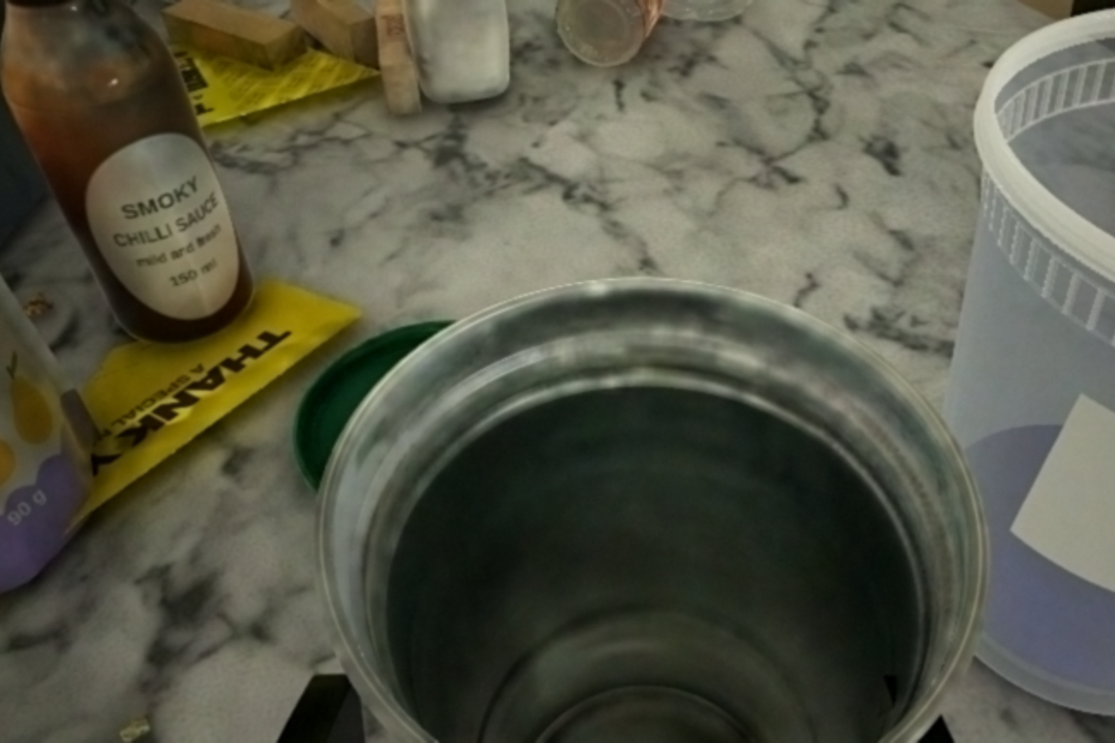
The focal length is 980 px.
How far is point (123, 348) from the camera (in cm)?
34.6
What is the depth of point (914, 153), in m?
0.435
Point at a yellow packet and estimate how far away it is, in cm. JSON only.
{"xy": [305, 74], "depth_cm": 47.8}
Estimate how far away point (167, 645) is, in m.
0.263
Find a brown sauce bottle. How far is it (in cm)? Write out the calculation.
Position in the image: (152, 210)
Opposite edges: (53, 195), (199, 122)
Size in the image = sqrt((199 - 53)^2 + (195 - 122)^2) = 163 px
True size: about 4.9 cm
Distance = focal length * true size / size in the image = 980 * 4.9 / 163 = 29.5 cm
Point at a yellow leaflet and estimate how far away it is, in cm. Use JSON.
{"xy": [166, 384], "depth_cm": 32.9}
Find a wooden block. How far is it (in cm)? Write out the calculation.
Position in the image: (219, 30)
Opposite edges: (167, 8), (304, 54)
Size in the image = sqrt((304 - 167)^2 + (54 - 8)^2) = 145 px
True size: about 7.7 cm
Distance = focal length * true size / size in the image = 980 * 7.7 / 145 = 52.0 cm
